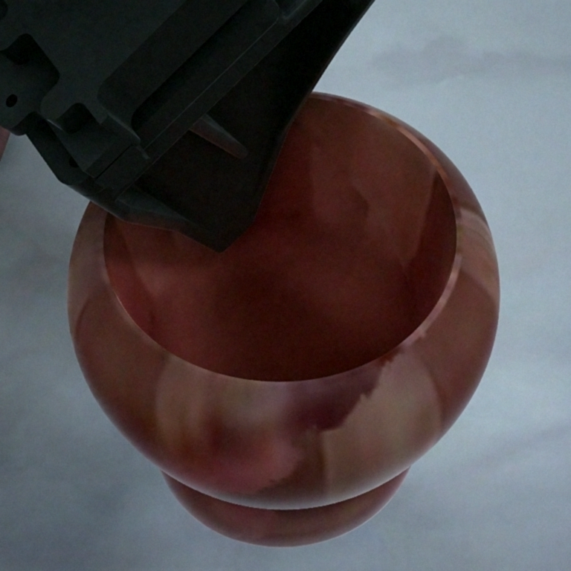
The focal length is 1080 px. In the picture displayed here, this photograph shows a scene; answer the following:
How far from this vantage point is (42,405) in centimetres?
37.8

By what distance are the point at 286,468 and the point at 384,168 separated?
7.7 centimetres

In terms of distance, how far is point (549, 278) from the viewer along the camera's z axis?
421 mm

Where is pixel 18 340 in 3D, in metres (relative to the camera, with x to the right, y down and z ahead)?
(-0.097, 0.020, 0.393)

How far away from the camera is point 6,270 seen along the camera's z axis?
41.0 centimetres

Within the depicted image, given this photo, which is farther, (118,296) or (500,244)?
(500,244)

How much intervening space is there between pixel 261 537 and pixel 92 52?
0.150m

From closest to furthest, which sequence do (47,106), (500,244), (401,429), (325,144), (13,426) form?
(47,106), (401,429), (325,144), (13,426), (500,244)

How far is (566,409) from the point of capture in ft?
1.274

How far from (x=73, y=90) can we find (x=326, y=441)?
0.084 m

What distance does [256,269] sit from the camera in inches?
11.32

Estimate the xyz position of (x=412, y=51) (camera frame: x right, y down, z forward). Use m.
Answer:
(0.057, -0.106, 0.489)

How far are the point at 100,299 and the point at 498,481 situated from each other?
0.195 m

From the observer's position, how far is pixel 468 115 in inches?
18.45

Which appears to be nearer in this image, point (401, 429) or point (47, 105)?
point (47, 105)

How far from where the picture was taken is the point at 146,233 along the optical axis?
257 millimetres

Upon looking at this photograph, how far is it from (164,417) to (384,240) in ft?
0.266

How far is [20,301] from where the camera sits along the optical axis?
402 mm

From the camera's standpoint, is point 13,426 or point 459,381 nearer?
point 459,381

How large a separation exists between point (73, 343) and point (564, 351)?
223 millimetres

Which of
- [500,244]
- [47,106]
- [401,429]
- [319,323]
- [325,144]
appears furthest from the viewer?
[500,244]

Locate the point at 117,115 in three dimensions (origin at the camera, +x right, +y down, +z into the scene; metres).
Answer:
(-0.028, -0.028, 0.180)

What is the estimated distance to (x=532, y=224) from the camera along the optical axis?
1.431 feet
